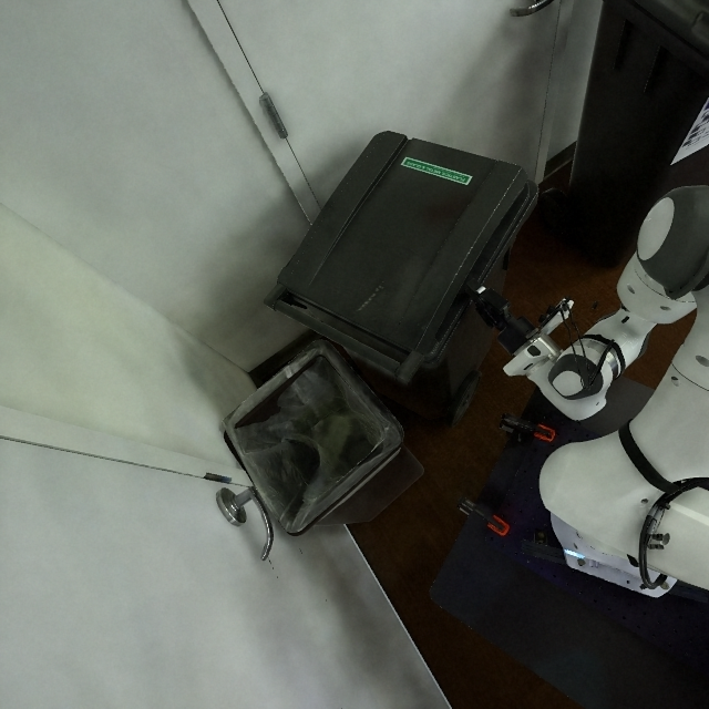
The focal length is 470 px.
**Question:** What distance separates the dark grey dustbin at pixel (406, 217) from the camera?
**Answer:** It's about 44.4 in away.

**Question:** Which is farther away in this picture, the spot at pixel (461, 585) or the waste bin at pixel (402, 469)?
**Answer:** The waste bin at pixel (402, 469) is the more distant one.

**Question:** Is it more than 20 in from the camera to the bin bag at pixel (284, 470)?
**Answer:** Yes.

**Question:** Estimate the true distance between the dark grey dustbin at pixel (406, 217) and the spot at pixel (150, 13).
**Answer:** Roughly 25.3 in.

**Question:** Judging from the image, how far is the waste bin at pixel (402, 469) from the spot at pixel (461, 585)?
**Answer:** 20.7 in

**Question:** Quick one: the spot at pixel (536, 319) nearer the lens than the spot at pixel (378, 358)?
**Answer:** No.

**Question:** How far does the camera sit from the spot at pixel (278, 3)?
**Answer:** 38.3 in, roughly.

